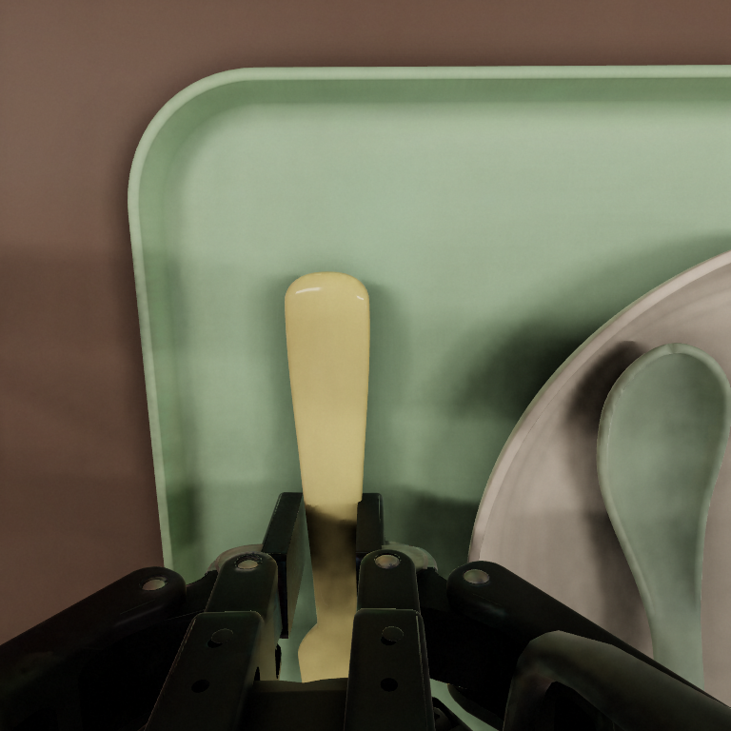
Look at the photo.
**Question:** Compute the depth of the light green spoon seen at (688, 407) in camera coordinates. No need to be exact.
**Answer:** 6 inches.

**Question:** Compute the depth of the spot at pixel (729, 672) in camera coordinates. No need to be exact.
**Answer:** 7 inches.

**Question:** Compute the depth of the spot at pixel (521, 385) in camera coordinates. No need to be exact.
**Answer:** 6 inches.

**Question:** Compute the depth of the spot at pixel (726, 158) in camera coordinates. No need to be exact.
**Answer:** 6 inches.

**Question:** Compute the depth of the spot at pixel (385, 656) in camera coordinates. No need to be exact.
**Answer:** 3 inches.

